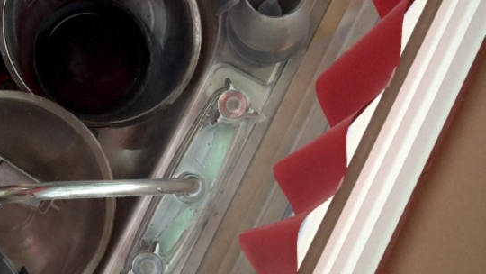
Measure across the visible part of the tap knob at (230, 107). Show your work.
Physical span ~ 5.0 cm
Endpoints: (212, 125), (244, 95)
Span in the image = sqrt((244 - 212)**2 + (125 - 95)**2) = 44 px
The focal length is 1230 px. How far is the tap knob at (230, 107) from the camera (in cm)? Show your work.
Depth = focal length * physical span / span in the image = 1230 * 5.0 / 44 = 139.8 cm
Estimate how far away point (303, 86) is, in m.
1.48
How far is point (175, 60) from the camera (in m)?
1.52
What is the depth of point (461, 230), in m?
0.51
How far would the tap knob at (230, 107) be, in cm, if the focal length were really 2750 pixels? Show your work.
Depth = focal length * physical span / span in the image = 2750 * 5.0 / 44 = 312.5 cm
